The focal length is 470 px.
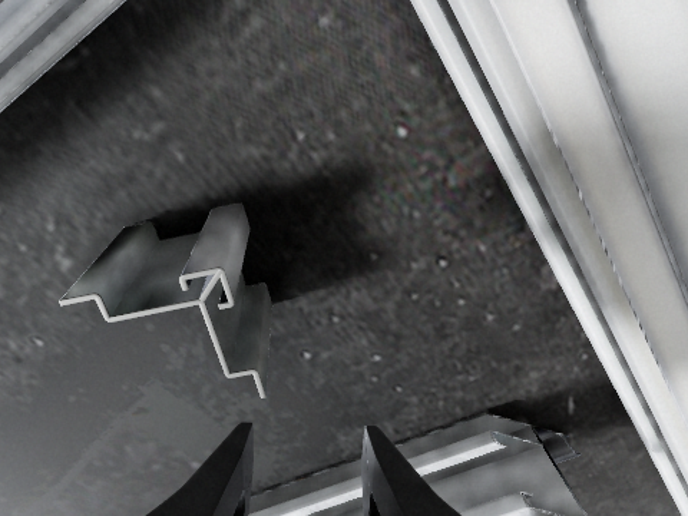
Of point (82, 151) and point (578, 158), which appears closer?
point (578, 158)

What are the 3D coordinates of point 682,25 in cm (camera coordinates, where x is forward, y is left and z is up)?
(10.6, -7.2, 5.0)

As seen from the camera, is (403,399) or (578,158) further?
(403,399)

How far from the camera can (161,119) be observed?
0.16m

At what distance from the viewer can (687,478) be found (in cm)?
19.5

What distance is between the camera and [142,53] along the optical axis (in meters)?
0.15

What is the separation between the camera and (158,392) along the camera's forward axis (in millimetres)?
215

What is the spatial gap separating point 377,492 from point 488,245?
0.13 m

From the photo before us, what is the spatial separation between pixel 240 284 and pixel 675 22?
15.0 centimetres

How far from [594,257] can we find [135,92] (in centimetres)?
15.8

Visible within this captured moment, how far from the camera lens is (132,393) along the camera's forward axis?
0.21 m

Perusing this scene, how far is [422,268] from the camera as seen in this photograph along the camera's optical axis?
0.20m

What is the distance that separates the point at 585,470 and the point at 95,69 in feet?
0.99

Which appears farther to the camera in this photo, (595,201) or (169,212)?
(169,212)

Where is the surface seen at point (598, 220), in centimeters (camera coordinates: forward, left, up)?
(11.5, -6.0, 0.9)

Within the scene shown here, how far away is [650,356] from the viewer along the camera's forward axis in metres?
0.16

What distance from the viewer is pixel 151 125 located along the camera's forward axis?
0.16 m
